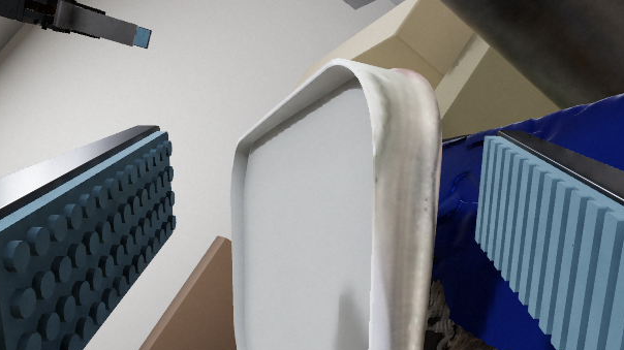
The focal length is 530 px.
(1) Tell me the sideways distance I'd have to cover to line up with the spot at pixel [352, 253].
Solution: It comes to 0.01 m right.
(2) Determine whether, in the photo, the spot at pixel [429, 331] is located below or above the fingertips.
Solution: The spot at pixel [429, 331] appears below the fingertips in the photo.
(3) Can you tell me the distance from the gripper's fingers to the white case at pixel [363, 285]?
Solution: About 0.06 m straight-line.
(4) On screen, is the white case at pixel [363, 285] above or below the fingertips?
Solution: In the picture, the white case at pixel [363, 285] is below the fingertips.
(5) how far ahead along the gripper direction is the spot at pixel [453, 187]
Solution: I'd say 0.18 m.
